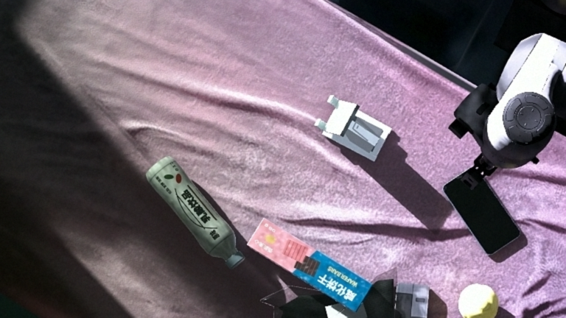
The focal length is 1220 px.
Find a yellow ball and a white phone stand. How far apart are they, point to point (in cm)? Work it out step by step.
Yellow ball: at (477, 302), depth ≈ 205.4 cm
White phone stand: at (360, 124), depth ≈ 213.9 cm
Offset in the image plane ≈ 35.7 cm
Depth offset = 213.9 - 205.4 = 8.5 cm
Straight-line distance = sqrt(offset in the image plane^2 + depth offset^2) = sqrt(35.7^2 + 8.5^2) = 36.7 cm
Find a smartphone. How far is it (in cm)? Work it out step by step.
Location: (493, 231)
Opposite edges: (457, 176), (505, 245)
Size in the image = sqrt((505 - 457)^2 + (245 - 176)^2) = 84 px
Physical size ≈ 14.7 cm
Depth = focal length * physical size / size in the image = 1220 * 14.7 / 84 = 213.5 cm
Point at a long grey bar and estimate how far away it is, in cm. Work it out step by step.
Location: (414, 308)
Opposite edges: (398, 300), (428, 302)
Size in the image = sqrt((428 - 398)^2 + (302 - 300)^2) = 30 px
Physical size ≈ 5.1 cm
Depth = focal length * physical size / size in the image = 1220 * 5.1 / 30 = 207.4 cm
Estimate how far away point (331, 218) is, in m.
2.158
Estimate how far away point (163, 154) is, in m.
2.192
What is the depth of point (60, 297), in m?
2.163
